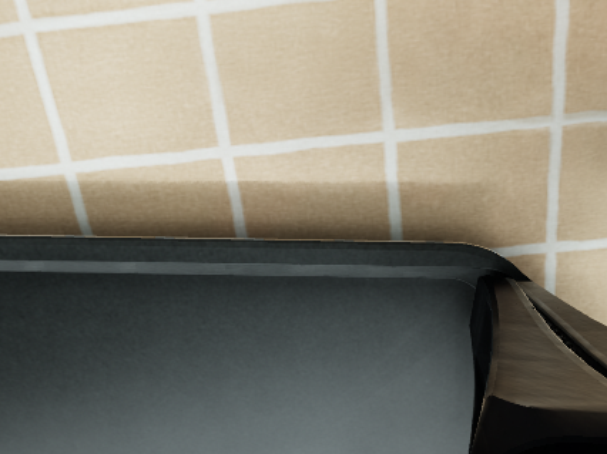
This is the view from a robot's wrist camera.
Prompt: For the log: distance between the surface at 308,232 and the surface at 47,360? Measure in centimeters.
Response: Straight line: 9.5 centimetres.

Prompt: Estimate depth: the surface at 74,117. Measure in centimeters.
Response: Around 12.5 centimetres.

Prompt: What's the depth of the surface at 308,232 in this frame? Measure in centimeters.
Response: Approximately 12.5 centimetres.

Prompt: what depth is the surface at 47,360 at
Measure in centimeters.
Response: I'd estimate 14.2 centimetres.

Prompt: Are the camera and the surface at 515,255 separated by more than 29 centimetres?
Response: nope

